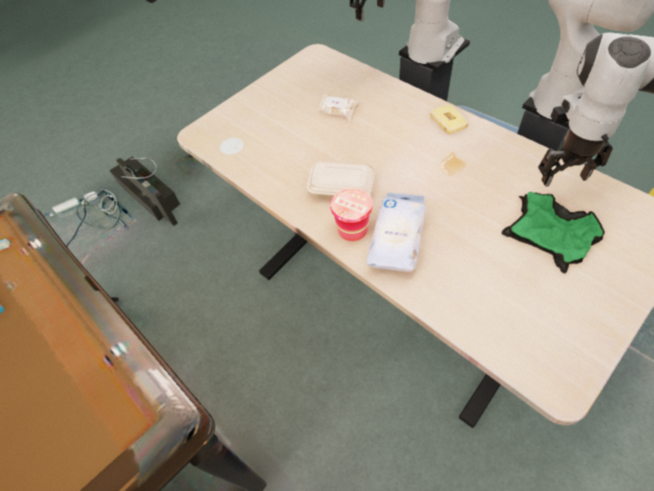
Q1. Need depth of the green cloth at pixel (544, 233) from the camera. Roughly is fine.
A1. 116 centimetres, roughly.

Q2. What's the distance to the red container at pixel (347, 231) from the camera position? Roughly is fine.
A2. Its depth is about 119 centimetres.

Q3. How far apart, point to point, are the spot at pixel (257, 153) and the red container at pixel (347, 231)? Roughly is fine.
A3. roughly 46 centimetres

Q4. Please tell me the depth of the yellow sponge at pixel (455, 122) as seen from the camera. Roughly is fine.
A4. Looks like 143 centimetres.

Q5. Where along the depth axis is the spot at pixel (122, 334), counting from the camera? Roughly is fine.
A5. About 107 centimetres from the camera.

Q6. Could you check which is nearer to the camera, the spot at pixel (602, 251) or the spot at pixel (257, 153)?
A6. The closer one is the spot at pixel (602, 251).

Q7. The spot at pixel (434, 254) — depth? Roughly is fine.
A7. 118 centimetres from the camera.

